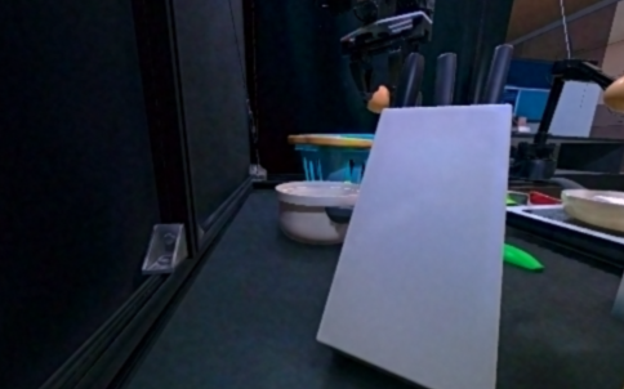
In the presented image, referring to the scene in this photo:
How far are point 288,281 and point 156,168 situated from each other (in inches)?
5.19

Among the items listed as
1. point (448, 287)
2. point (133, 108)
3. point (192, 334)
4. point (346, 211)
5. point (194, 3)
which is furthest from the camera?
point (194, 3)

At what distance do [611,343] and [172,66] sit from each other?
0.336 metres

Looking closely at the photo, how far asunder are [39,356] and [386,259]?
15.5cm

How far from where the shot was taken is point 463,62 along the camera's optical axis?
2.719ft

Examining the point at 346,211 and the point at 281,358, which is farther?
the point at 346,211

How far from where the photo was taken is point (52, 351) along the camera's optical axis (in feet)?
0.407

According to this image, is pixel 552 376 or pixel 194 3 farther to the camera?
pixel 194 3

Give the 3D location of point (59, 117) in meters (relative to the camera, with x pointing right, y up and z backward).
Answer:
(-0.111, 0.034, -0.129)

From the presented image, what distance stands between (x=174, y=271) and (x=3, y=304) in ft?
0.290

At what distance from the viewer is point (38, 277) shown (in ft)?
0.375

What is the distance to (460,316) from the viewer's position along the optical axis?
0.090 metres

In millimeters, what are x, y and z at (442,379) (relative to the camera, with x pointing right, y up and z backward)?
(52, -72, -85)

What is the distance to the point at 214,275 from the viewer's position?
22.3 centimetres

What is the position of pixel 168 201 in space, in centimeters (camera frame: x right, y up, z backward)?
(-10.5, -0.7, -20.4)

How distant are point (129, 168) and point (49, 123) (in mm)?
58

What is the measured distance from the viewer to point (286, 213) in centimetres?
28.2

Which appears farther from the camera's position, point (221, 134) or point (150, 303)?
point (221, 134)

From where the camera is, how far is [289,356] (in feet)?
0.433

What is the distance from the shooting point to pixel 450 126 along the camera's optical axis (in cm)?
12.5

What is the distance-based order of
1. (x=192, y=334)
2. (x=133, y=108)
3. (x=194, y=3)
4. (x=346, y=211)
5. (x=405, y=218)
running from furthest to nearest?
(x=194, y=3)
(x=346, y=211)
(x=133, y=108)
(x=192, y=334)
(x=405, y=218)

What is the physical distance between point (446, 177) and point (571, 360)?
0.127 meters

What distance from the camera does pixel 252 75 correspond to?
75.3 cm
